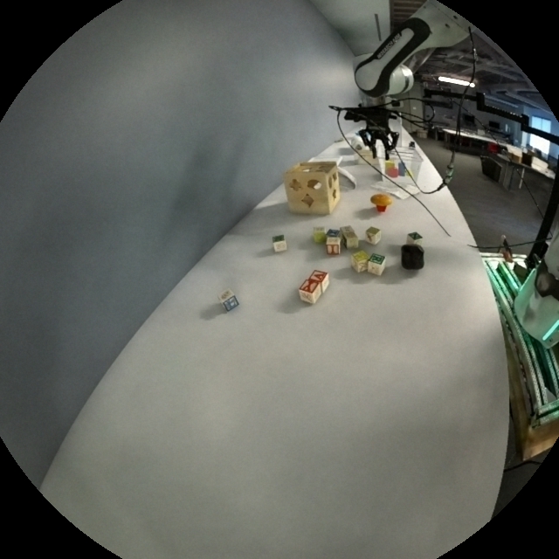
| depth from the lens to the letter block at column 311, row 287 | 0.407 m. |
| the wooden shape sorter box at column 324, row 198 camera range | 0.631 m. |
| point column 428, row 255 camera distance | 0.440 m. |
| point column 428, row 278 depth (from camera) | 0.393 m. |
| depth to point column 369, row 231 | 0.504 m. |
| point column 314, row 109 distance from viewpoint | 1.205 m. |
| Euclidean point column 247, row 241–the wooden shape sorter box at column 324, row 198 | 0.267 m. |
